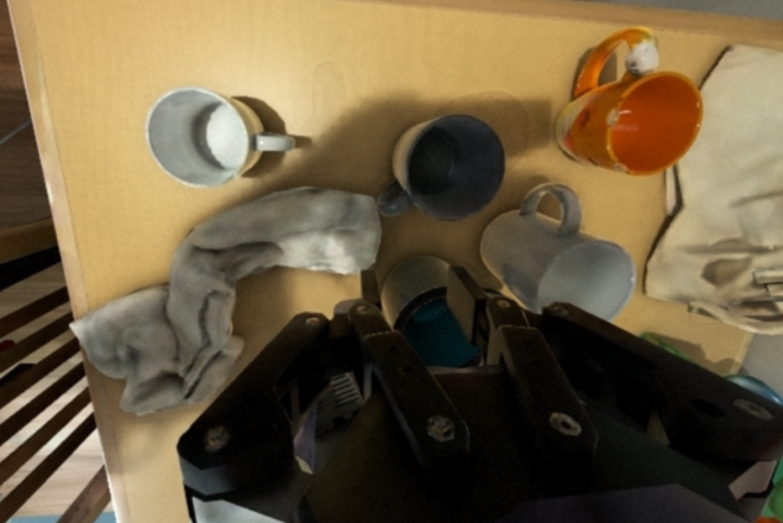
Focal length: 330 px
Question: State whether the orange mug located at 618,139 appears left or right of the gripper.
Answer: right

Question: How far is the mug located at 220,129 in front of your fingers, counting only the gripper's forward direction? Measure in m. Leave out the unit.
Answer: 0.194

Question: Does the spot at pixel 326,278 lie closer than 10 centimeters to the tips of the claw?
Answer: No.

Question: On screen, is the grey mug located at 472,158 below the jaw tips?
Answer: No.

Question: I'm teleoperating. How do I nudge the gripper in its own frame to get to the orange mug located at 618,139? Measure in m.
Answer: right: 0.255, up: 0.068, forward: 0.194

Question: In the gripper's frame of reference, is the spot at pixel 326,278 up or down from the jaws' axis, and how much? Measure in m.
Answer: down: 0.092

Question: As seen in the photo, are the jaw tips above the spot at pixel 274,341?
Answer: Yes.

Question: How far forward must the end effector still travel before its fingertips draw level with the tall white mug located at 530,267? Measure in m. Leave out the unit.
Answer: 0.105

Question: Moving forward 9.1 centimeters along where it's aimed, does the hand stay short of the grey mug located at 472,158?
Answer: Yes.

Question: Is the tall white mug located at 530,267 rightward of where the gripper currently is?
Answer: Yes.

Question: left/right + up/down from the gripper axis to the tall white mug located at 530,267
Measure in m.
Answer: right: 0.126, down: 0.038

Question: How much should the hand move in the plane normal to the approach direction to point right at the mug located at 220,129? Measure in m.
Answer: left: 0.158, up: 0.078

